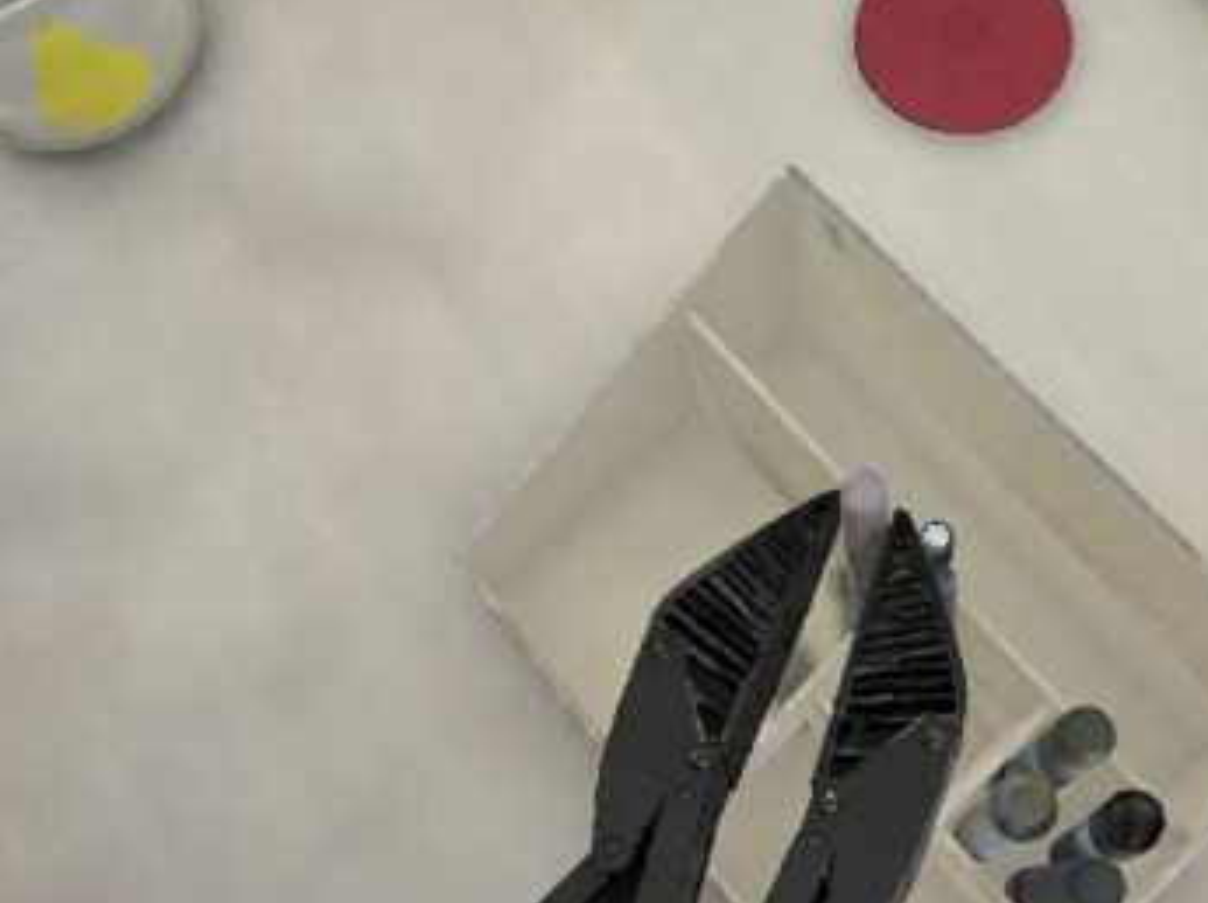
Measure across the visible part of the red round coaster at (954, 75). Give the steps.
Real span ≈ 9.1 cm
Edges: (855, 40), (1074, 40)
Apparent span = 1074 − 855 = 219 px
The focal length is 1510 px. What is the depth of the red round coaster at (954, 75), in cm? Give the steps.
Distance from the camera = focal length × real span ÷ apparent span = 1510 × 9.1 ÷ 219 = 62.7 cm
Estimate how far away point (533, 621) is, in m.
0.54
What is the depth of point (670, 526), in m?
0.55
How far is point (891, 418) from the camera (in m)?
0.56
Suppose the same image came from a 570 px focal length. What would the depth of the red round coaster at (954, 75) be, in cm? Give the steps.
Distance from the camera = focal length × real span ÷ apparent span = 570 × 9.1 ÷ 219 = 23.7 cm
